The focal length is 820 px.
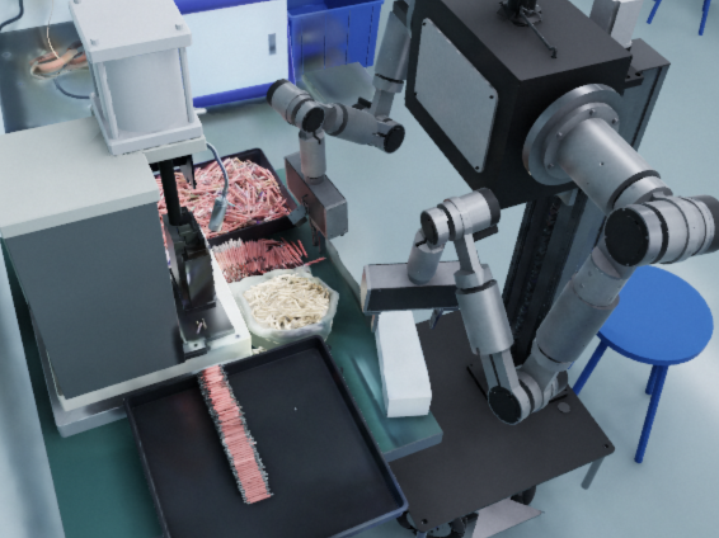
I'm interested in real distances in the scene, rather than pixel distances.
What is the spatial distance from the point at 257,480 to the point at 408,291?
0.364m

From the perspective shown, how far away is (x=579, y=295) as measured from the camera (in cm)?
100.6

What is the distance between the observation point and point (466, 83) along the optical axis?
1146 mm

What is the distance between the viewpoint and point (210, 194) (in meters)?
1.641

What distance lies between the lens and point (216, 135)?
3.067 metres

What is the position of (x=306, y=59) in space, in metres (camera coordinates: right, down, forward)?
(-0.211, -0.843, 3.270)

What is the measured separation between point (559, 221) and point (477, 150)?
446 mm

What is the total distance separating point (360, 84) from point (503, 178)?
2.224 meters

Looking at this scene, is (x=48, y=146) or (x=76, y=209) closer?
(x=76, y=209)

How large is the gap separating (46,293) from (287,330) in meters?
0.417

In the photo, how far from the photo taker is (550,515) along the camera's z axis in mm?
2068

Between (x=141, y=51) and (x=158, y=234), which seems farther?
(x=158, y=234)

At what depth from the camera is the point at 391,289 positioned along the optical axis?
1195 mm

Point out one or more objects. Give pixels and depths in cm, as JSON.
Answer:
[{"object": "stool", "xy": [668, 312], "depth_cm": 195.0}, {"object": "crimping machine", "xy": [95, 301], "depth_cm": 116.0}, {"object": "pink-red tubes", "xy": [275, 213], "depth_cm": 164.8}, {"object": "long white block", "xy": [394, 363], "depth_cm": 137.9}]

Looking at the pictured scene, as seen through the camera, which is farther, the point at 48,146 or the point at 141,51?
the point at 48,146

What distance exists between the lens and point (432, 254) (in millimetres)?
1113

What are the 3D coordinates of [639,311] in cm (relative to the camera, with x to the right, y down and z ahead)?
(67.3, 10.2, 194.8)

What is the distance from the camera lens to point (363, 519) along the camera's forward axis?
1.207 metres
